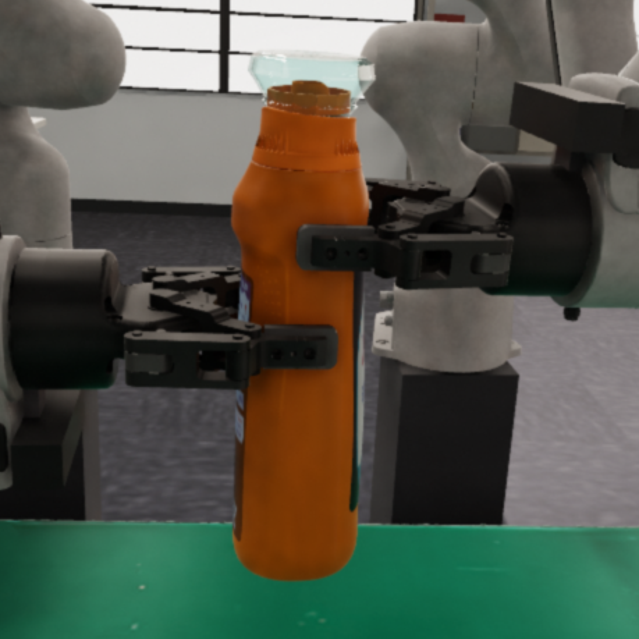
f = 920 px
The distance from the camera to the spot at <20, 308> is 46.0 centimeters.
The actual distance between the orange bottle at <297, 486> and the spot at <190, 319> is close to 10.8 centimeters.
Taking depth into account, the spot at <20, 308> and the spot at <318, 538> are 20.2 centimeters apart.
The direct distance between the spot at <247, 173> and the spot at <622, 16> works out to 35.8 centimeters.
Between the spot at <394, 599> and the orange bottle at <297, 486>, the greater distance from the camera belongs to the spot at <394, 599>.
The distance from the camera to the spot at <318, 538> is 51.5 centimeters.
